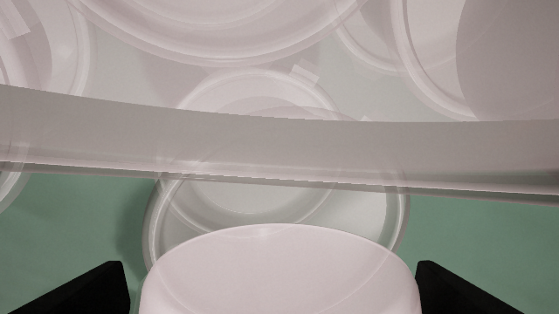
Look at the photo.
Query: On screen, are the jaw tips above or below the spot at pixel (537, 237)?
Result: The jaw tips appear below the spot at pixel (537, 237) in the 2D image.
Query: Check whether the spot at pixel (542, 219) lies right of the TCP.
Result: Yep.
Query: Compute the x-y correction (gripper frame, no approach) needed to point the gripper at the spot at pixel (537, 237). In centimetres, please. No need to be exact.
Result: You'd move 18 centimetres right and 10 centimetres down.
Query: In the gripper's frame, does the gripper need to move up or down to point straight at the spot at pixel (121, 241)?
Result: The gripper should go down.
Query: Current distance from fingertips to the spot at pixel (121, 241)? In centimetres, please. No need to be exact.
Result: I estimate 13 centimetres.
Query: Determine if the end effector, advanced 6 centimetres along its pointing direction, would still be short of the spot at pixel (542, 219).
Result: Yep.
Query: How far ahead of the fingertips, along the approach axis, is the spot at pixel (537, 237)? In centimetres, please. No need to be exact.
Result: 15 centimetres.
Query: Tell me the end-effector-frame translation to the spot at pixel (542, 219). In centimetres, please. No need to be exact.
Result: Move the gripper 18 centimetres right, 8 centimetres down and 15 centimetres forward.
